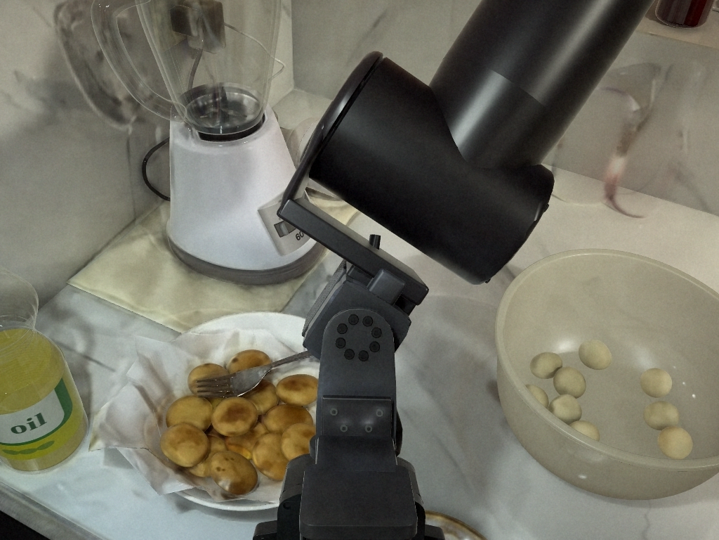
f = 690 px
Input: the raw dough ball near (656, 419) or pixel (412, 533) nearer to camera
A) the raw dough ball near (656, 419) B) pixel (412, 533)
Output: B
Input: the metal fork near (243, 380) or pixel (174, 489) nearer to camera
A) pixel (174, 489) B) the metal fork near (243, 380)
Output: A
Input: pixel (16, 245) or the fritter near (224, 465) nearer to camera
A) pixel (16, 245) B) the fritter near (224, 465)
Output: B
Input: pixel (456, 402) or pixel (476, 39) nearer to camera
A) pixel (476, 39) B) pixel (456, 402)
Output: A
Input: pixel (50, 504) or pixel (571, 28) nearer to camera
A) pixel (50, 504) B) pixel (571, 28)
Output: B
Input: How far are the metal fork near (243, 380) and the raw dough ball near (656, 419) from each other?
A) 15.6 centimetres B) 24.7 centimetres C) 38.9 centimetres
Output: C
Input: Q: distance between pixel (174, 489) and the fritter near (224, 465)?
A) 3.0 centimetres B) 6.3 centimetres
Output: B
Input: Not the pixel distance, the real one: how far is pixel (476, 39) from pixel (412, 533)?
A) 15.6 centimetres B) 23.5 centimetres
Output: B
